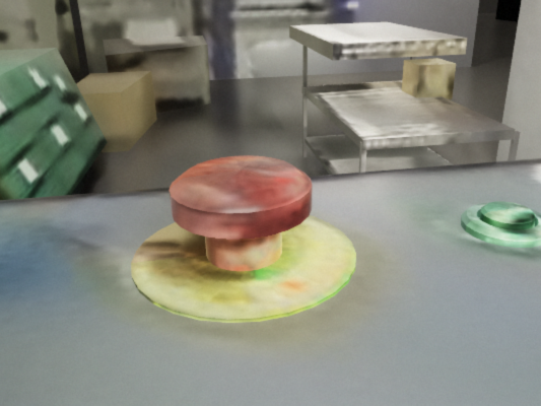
Please determine how far apart the green button @ (512, 220) and the red emergency stop @ (227, 195) are.
Answer: distance from the green button @ (512, 220) to the red emergency stop @ (227, 195) is roughly 3.4 inches
Please determine how far apart point (286, 182) and point (254, 234) are.
Answer: distance from point (286, 182) to point (254, 234) is roughly 0.7 inches
Please determine how far apart point (293, 196) and point (521, 225) are.
Answer: distance from point (293, 196) to point (521, 225) is roughly 2.9 inches
Please determine how far apart point (271, 187) and point (263, 212) are.
Answer: distance from point (271, 187) to point (263, 212) is roughly 0.3 inches
What's the additional depth of point (521, 225) compared with point (254, 234)?
Answer: The camera's distance to point (521, 225) is greater than its distance to point (254, 234) by 1.1 inches.
How much larger is the depth of the green button @ (512, 220) than that of the red emergency stop @ (227, 195)?
Answer: In this image, the green button @ (512, 220) is behind the red emergency stop @ (227, 195) by roughly 1.1 inches.
How far is point (271, 187) from me, looking through this camera?
Answer: From the viewpoint of this photo, point (271, 187) is 5.1 inches away.
